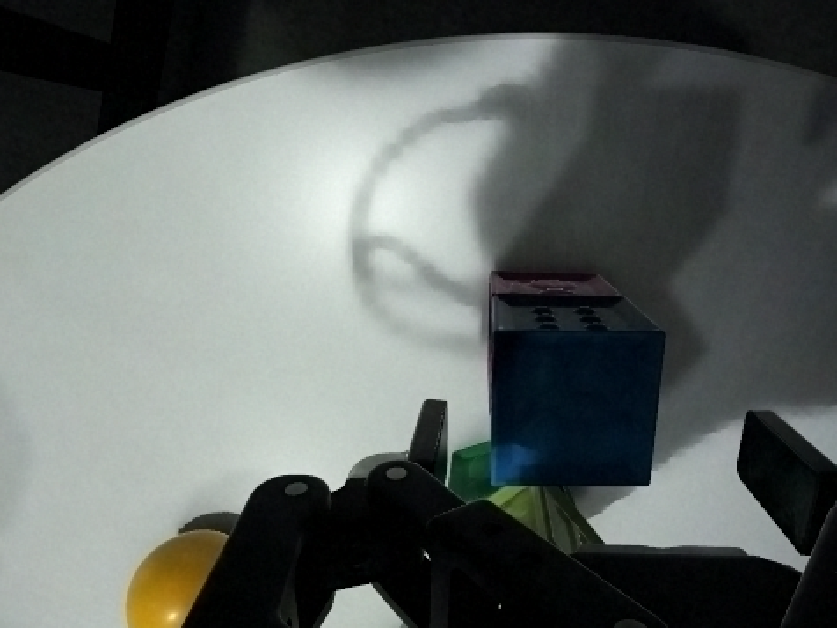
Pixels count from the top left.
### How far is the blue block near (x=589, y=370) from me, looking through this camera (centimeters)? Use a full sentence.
The blue block near (x=589, y=370) lies at roughly 17.3 cm from the camera.

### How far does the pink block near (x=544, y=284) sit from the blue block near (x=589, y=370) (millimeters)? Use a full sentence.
As the crow flies, the blue block near (x=589, y=370) to the pink block near (x=544, y=284) is 82 mm.

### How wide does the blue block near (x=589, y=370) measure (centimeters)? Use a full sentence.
In reality, the blue block near (x=589, y=370) is 5.3 cm wide.

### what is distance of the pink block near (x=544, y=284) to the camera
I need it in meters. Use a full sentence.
The depth of the pink block near (x=544, y=284) is 0.247 m.

